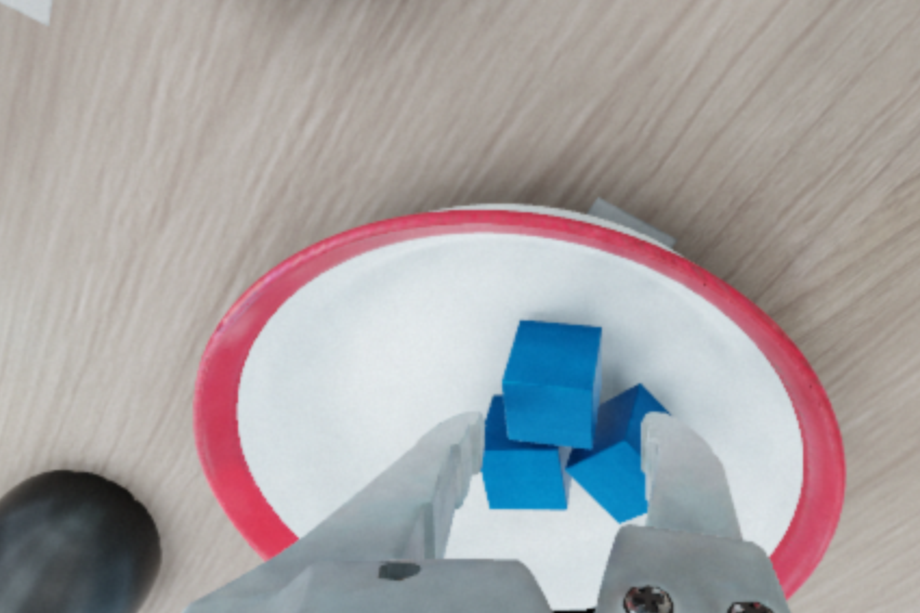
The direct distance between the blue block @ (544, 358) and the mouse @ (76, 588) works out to 18 cm.
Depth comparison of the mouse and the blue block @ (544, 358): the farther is the mouse.
